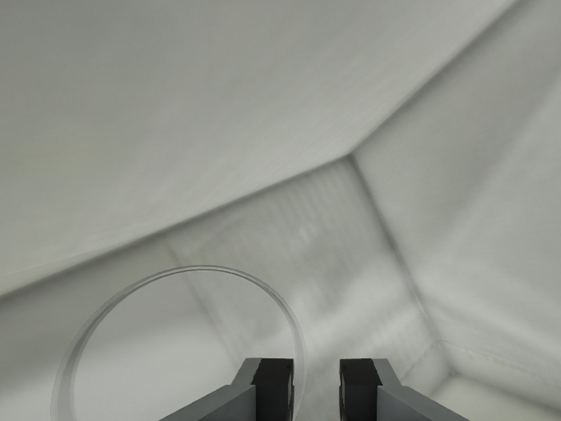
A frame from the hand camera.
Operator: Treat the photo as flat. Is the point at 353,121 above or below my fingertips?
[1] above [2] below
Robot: 1
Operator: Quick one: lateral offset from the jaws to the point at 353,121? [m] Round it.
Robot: right 0.01m
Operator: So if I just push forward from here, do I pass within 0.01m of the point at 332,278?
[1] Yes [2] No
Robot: 2
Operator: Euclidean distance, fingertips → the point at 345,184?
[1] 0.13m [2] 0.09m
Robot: 2
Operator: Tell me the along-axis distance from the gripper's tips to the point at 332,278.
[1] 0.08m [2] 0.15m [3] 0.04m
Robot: 3
